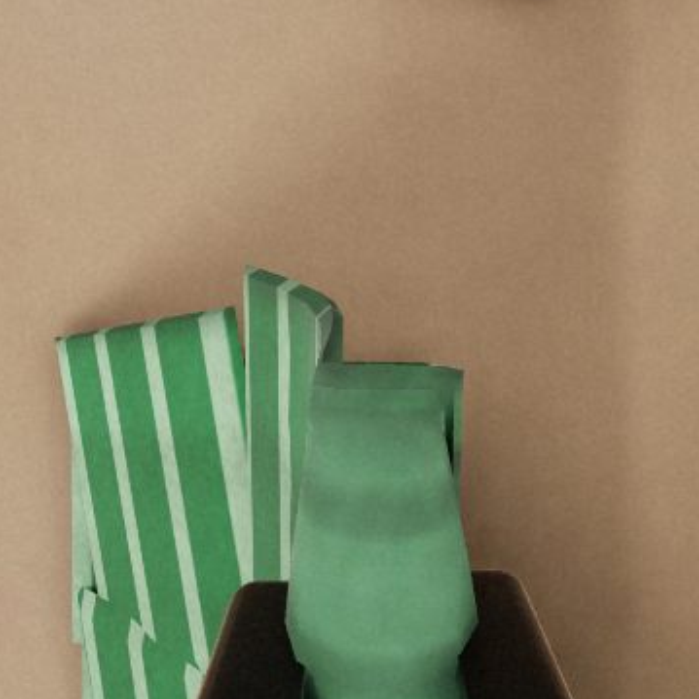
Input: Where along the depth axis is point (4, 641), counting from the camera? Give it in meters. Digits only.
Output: 0.240
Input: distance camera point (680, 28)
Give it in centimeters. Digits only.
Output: 20.6
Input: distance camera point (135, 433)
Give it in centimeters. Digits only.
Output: 18.7
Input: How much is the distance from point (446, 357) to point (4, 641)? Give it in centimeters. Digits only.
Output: 14.8
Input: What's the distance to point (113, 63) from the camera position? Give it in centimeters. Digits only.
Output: 21.3
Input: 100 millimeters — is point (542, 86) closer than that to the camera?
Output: no
